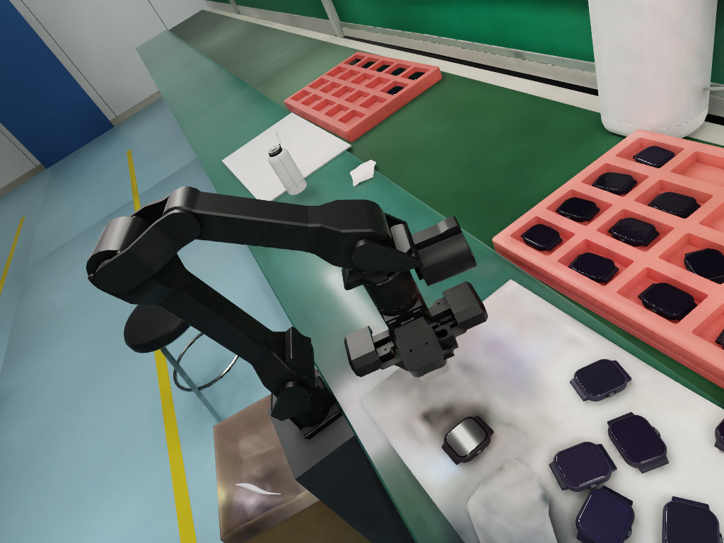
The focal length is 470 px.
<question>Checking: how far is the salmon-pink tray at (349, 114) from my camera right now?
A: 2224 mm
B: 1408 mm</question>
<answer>B</answer>
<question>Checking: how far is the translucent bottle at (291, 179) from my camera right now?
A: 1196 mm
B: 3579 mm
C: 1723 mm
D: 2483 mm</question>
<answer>A</answer>
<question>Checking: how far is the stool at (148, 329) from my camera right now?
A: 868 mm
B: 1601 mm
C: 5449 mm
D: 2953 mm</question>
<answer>B</answer>
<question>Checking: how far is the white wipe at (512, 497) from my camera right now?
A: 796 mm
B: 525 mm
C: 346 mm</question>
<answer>B</answer>
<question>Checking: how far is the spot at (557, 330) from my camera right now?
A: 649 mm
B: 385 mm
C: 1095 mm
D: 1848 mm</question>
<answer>A</answer>
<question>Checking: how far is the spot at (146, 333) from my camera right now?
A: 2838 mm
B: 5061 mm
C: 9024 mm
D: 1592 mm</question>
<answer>D</answer>
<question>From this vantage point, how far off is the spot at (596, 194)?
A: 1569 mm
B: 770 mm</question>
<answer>B</answer>
